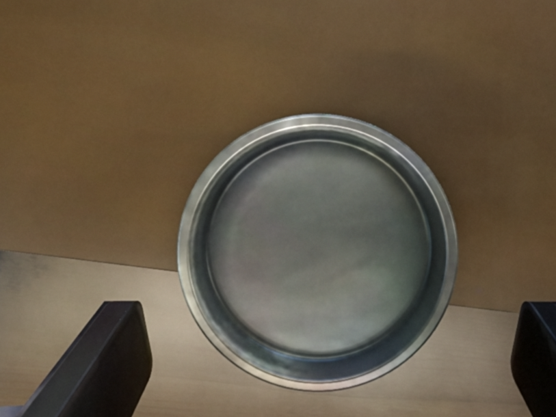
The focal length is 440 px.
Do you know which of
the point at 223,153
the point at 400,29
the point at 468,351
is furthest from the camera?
the point at 468,351

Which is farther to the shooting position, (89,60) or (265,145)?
(89,60)

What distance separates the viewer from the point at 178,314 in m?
0.308

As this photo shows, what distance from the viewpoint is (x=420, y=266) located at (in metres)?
0.109

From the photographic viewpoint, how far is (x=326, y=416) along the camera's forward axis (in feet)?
1.003

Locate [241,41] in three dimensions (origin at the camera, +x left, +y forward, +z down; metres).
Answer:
(0.012, 0.156, -0.059)

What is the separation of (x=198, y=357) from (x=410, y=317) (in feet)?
0.755

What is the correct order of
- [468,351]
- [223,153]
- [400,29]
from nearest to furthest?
1. [223,153]
2. [400,29]
3. [468,351]

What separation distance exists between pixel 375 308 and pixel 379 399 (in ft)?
0.720

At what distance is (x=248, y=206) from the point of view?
112mm

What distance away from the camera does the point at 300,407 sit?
0.307 meters

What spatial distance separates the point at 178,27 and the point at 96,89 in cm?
3.6

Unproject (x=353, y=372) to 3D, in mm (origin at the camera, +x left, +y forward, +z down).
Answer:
(-19, 107, 39)

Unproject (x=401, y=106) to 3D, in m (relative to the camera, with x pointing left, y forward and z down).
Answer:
(-0.044, 0.152, -0.036)

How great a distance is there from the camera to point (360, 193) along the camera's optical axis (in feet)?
0.357

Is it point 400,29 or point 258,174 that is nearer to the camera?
point 258,174

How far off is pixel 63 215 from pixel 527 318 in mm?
154

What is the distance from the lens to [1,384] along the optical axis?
0.329 m

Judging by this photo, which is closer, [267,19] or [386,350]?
[386,350]

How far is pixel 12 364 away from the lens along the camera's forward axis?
326mm

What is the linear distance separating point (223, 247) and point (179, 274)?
0.041 ft

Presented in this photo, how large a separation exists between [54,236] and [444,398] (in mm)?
258

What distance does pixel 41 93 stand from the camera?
16.6 centimetres
